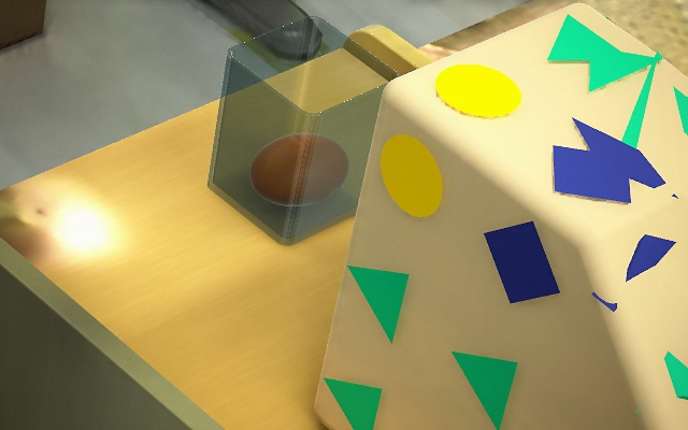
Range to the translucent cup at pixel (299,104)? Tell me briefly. Somewhere near 1325 mm.
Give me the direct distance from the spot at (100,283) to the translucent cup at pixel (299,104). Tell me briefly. Around 146 mm.
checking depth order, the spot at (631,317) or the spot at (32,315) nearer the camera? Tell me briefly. The spot at (631,317), I think.
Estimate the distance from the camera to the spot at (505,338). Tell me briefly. It's roughly 1080 mm from the lens.
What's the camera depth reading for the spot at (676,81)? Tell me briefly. 1122 mm, roughly.
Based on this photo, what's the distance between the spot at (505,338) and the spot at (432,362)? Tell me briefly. My estimate is 48 mm.
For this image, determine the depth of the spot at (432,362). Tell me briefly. I'd say 1118 mm.
